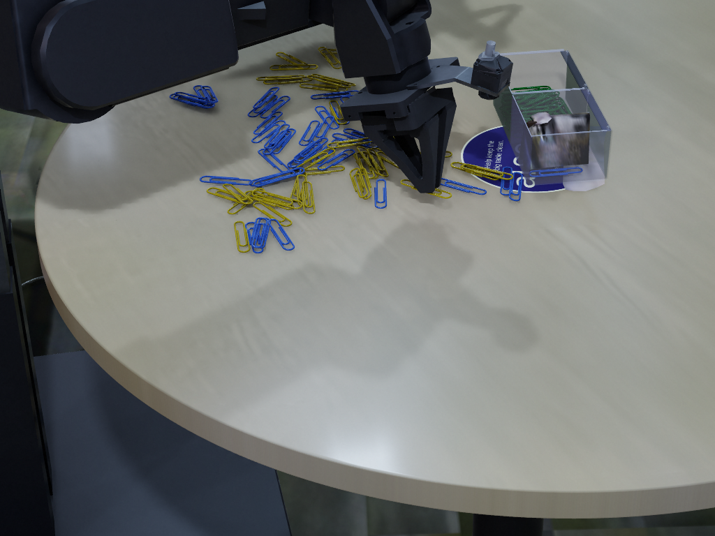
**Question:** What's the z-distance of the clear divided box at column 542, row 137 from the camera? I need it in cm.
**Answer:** about 137 cm

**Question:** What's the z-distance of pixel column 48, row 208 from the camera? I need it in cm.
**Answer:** about 138 cm

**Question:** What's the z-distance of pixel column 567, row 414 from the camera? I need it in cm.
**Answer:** about 113 cm

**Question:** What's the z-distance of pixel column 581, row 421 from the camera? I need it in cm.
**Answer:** about 113 cm

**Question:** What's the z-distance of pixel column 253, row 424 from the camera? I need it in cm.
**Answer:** about 113 cm

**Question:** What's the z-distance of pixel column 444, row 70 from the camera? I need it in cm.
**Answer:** about 130 cm

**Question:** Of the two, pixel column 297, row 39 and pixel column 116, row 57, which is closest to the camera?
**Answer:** pixel column 116, row 57

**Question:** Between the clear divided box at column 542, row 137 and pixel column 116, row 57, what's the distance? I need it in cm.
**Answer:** about 42 cm

